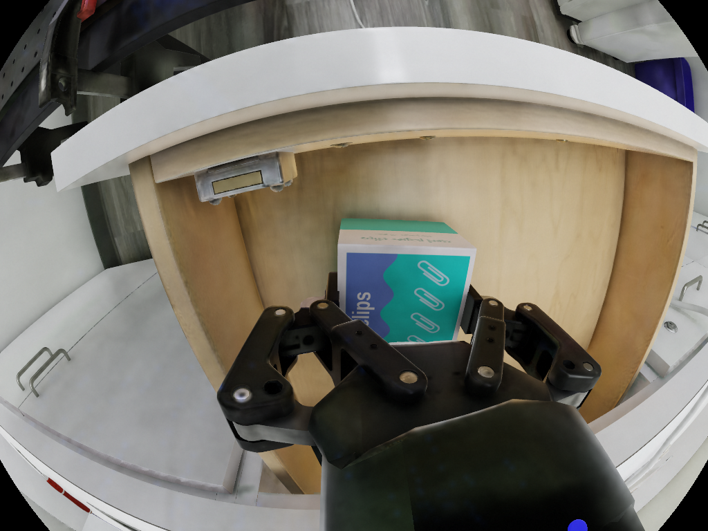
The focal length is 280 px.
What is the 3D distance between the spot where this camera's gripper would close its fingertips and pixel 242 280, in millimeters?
100

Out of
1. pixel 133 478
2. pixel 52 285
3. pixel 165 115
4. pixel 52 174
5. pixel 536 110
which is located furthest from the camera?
pixel 52 285

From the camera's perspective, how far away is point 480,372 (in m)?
0.076

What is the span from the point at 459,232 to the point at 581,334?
0.737 ft

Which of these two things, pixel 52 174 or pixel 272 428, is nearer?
pixel 272 428

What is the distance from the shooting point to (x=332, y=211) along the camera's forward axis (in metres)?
0.182

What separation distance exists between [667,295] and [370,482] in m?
0.298

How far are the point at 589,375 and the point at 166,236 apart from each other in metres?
0.178

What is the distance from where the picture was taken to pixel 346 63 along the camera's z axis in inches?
2.42

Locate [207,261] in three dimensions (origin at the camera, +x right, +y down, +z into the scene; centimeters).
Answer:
(-7.7, -0.2, 13.2)

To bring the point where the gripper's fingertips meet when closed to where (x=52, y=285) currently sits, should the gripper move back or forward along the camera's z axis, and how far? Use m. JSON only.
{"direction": "forward", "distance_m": 0.365}

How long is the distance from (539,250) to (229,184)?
230 mm

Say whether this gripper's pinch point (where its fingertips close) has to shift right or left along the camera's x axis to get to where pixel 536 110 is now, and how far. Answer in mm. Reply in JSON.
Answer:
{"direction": "right", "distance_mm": 50}

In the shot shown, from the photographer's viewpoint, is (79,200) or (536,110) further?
(79,200)

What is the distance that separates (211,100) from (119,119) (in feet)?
0.125

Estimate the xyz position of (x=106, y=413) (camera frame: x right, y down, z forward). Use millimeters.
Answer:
(-290, 174, 200)

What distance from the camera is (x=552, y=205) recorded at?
0.604 feet

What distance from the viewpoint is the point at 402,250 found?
13.2 centimetres

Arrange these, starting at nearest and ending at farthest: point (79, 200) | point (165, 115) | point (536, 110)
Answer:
point (165, 115), point (536, 110), point (79, 200)

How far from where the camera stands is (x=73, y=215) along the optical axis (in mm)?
653

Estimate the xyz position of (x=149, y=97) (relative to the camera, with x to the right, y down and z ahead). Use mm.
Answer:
(-64, -53, 59)

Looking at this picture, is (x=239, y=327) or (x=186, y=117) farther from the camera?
(x=239, y=327)

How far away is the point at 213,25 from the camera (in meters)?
0.608

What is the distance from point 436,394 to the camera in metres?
0.077

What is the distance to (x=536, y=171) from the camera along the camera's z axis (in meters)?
0.174

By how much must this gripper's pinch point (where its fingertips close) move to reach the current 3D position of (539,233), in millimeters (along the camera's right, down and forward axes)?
(128, -37, 17)

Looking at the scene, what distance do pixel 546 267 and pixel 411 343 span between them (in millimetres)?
183
